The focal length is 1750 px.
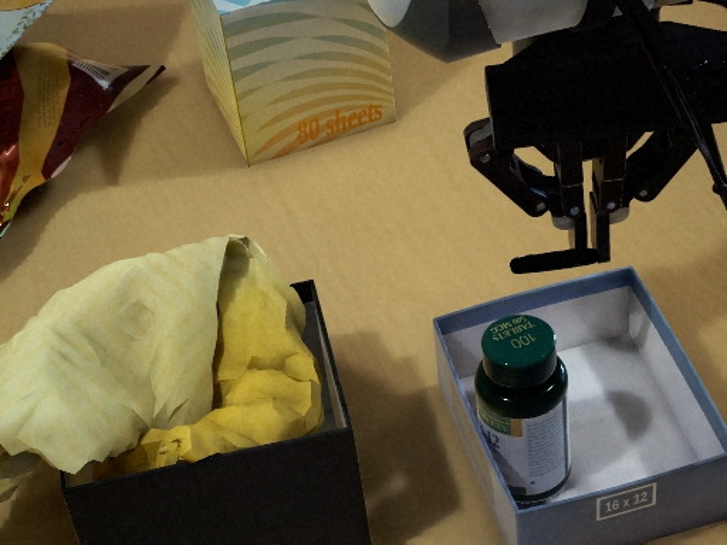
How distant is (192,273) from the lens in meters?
0.946

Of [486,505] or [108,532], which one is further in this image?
[486,505]

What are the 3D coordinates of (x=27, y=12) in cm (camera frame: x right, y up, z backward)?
(-22.4, 17.4, -116.7)

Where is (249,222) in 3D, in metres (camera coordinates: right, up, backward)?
(-0.078, 0.034, -1.190)

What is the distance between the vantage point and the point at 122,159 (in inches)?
49.40

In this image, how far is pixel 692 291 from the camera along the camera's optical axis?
1096 mm

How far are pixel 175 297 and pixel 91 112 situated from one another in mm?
340

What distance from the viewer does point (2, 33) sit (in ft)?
3.749

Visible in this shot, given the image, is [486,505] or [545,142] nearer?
[545,142]

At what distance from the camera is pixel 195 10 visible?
1.251 m

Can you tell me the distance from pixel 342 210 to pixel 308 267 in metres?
0.059

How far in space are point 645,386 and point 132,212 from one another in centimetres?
38.5

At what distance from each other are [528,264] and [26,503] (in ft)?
1.074

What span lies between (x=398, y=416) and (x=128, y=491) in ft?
0.683

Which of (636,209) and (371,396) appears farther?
(636,209)

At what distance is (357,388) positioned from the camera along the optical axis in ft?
3.493

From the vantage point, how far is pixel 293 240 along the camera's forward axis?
3.841ft

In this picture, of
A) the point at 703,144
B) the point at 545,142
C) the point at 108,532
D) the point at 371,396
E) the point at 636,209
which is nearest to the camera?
the point at 703,144

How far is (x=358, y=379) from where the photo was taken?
107.0 centimetres

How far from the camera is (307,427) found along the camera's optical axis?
36.38 inches

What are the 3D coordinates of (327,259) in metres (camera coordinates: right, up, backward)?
(-0.024, 0.009, -1.154)

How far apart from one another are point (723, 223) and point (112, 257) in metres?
0.405

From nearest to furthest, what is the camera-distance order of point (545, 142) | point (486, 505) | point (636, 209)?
point (545, 142) < point (486, 505) < point (636, 209)
